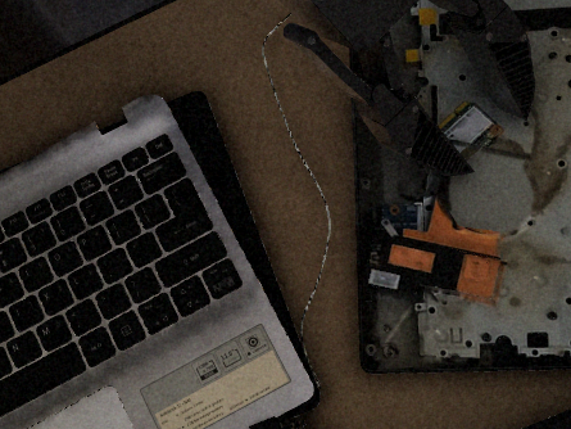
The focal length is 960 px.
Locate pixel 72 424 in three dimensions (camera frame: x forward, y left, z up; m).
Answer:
(0.530, 0.116, -0.115)

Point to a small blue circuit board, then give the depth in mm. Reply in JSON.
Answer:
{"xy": [398, 221], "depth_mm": 537}

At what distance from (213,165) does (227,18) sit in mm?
94

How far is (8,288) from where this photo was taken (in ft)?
1.81

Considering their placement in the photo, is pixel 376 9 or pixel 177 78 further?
pixel 177 78

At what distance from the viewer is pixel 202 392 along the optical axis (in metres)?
0.52

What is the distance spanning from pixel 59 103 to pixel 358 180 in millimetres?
189

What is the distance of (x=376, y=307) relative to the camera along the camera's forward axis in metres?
0.53

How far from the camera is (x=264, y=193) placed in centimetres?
55.7

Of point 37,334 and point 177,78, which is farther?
point 177,78

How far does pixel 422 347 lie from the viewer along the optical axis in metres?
0.52

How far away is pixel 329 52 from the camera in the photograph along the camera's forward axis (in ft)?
1.51

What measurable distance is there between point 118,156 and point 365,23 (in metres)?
0.19

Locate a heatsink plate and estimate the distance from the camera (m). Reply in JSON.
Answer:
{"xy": [443, 240], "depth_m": 0.528}

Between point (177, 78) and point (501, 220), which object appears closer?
point (501, 220)

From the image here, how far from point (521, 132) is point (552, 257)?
2.84 inches

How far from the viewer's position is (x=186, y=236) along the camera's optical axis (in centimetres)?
54.5

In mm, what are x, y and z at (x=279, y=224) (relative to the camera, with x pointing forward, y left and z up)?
(552, 4, -5)

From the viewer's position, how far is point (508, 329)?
513mm
